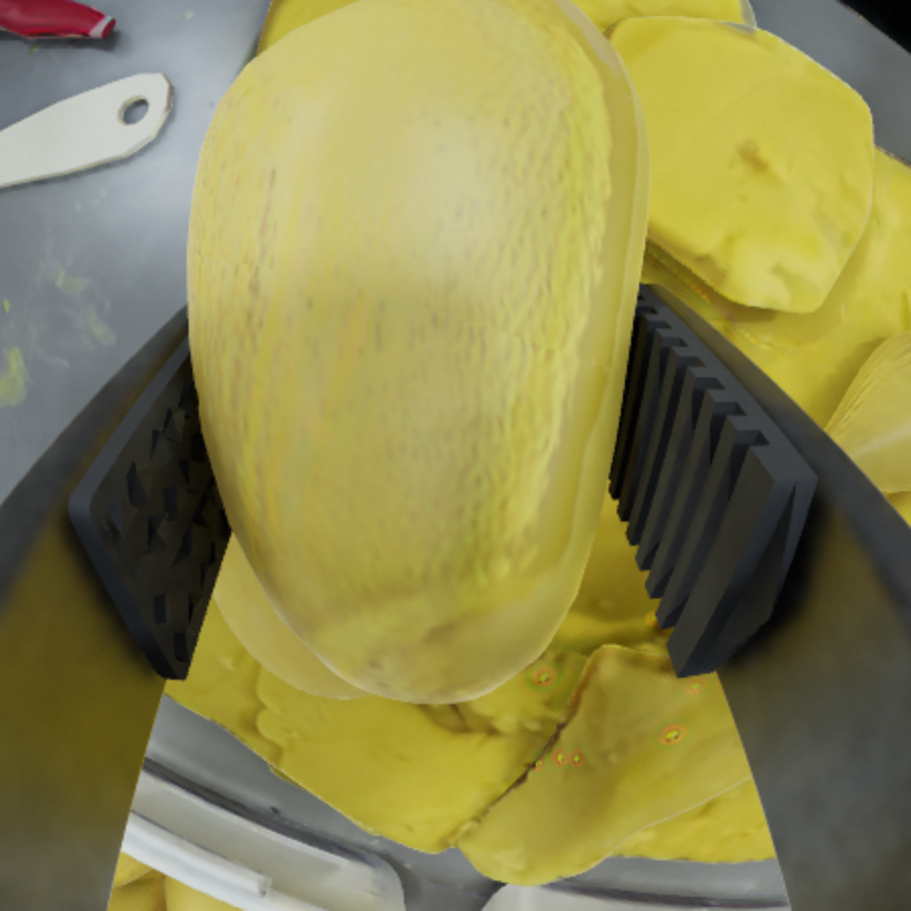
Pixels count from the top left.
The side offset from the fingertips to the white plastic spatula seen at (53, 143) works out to 16 centimetres to the left.
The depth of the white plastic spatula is 19 centimetres.
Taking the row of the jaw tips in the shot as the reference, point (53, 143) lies above it.
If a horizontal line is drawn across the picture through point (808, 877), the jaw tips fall above it.
